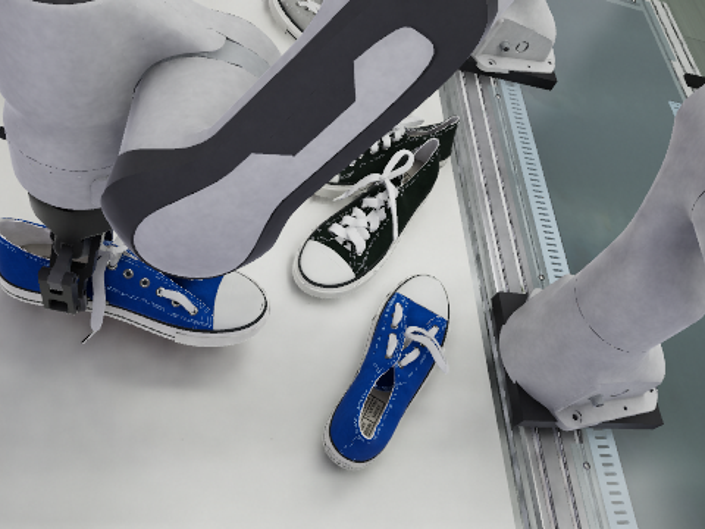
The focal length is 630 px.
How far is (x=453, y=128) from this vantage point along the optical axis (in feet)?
2.879

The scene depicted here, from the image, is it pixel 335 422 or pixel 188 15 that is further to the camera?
pixel 335 422

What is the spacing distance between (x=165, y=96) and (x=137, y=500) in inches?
15.27

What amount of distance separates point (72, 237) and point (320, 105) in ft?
0.976

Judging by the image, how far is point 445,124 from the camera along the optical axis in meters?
0.895

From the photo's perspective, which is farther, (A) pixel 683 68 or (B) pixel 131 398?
(A) pixel 683 68

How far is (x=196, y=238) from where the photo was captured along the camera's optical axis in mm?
355

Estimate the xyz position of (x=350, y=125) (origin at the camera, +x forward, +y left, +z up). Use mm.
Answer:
(314, 1, 69)

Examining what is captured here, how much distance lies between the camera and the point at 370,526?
0.633 metres

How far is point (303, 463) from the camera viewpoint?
0.647 metres

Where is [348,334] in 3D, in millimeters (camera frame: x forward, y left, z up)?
(738, 4, -81)

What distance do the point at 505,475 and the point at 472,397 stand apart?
94 millimetres

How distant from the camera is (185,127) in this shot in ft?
1.156

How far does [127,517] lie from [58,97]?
38.0 centimetres

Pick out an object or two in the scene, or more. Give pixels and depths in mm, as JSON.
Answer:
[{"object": "blue shoe", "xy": [395, 351], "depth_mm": 666}, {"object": "black shoe", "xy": [340, 256], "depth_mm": 743}]

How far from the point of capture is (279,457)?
0.643 meters

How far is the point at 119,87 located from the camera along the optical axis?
1.289ft

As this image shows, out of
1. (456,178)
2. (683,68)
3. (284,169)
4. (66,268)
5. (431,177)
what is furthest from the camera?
(683,68)
